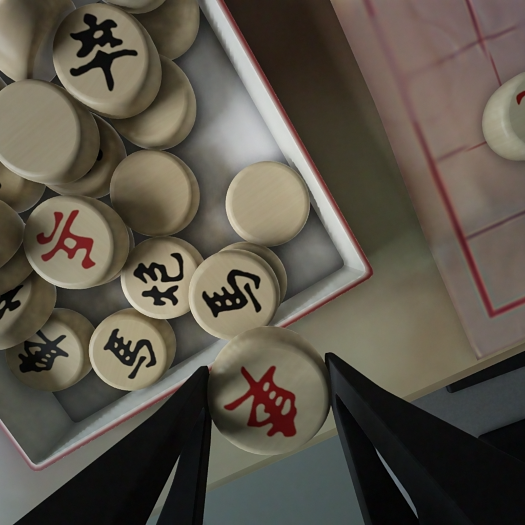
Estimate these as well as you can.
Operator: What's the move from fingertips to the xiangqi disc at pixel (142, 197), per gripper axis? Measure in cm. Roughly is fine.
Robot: left by 6, up by 6, forward by 7
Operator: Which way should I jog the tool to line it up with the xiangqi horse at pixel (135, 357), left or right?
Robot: left
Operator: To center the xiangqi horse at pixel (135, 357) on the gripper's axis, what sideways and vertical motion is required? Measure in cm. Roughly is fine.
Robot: left by 7, down by 3
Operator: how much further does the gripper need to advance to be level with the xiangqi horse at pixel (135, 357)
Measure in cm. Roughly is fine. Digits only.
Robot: 4
